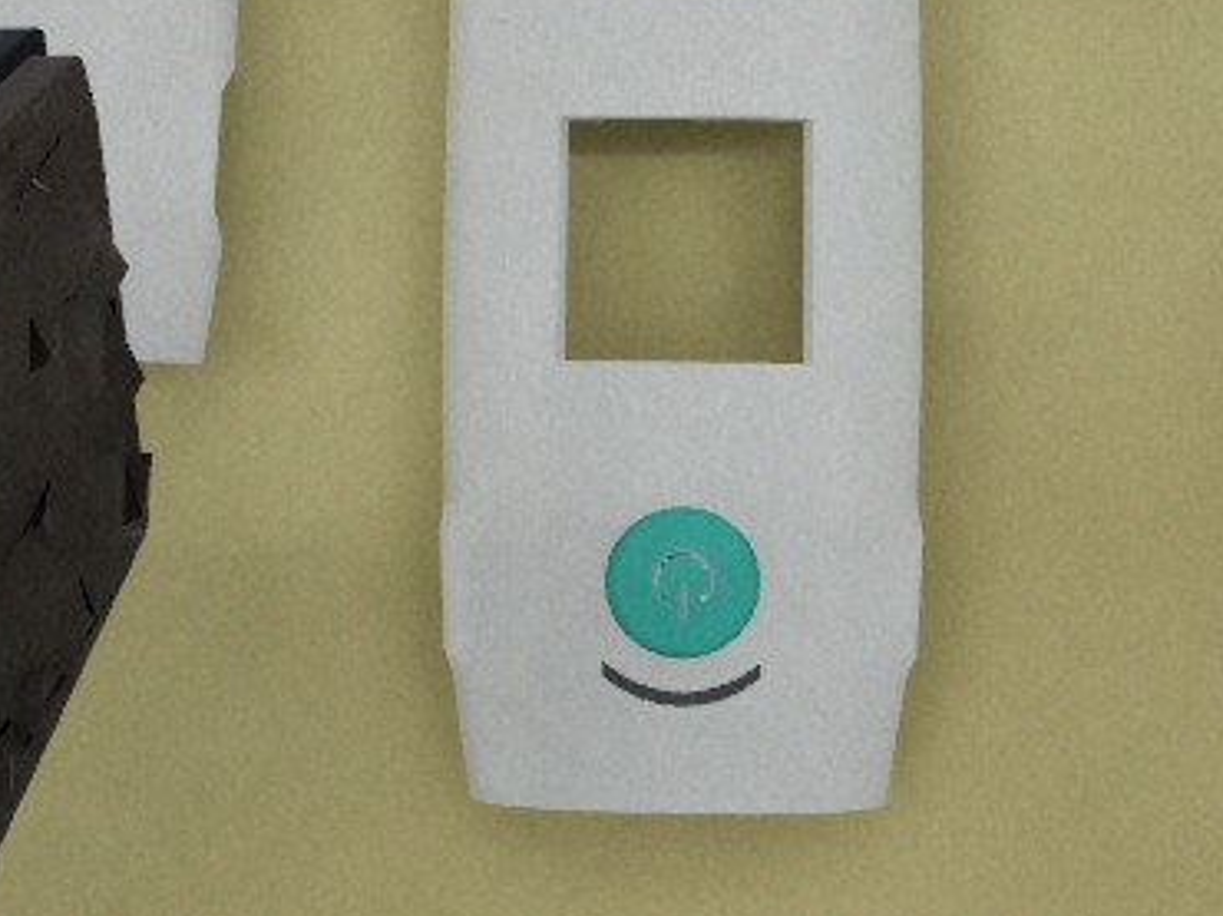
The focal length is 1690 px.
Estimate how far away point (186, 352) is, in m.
0.139
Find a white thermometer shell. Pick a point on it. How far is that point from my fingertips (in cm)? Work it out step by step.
Where the fingertips would meet: pixel (696, 300), depth ≈ 8.0 cm
White thermometer shell: pixel (695, 534), depth ≈ 13.2 cm
Ahead = object depth − fingertip depth = 13.2 − 8.0 = 5.2 cm
Right of the fingertips ≈ 0.3 cm
Down from the fingertips ≈ 1.7 cm
Total distance = √(ahead² + right² + down²) = √(5.2² + 0.3² + 1.7²) = 5.5 cm
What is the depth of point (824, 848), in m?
0.140
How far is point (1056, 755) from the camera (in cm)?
13.9
